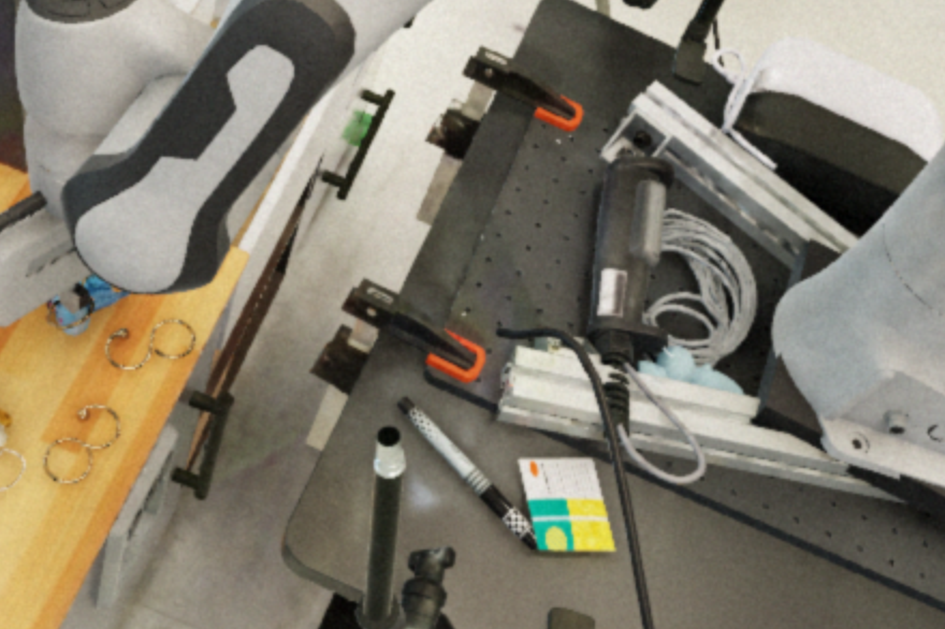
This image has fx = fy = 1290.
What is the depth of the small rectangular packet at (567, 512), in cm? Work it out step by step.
Actual span ≈ 6.6 cm
Endpoints: (556, 459), (576, 549)
Apparent span = sqrt((576 - 556)^2 + (549 - 459)^2) = 92 px
Depth = focal length * actual span / apparent span = 1290 * 6.6 / 92 = 92.5 cm
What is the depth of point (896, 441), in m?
0.937
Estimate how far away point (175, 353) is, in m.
1.051
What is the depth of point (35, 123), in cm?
82.0
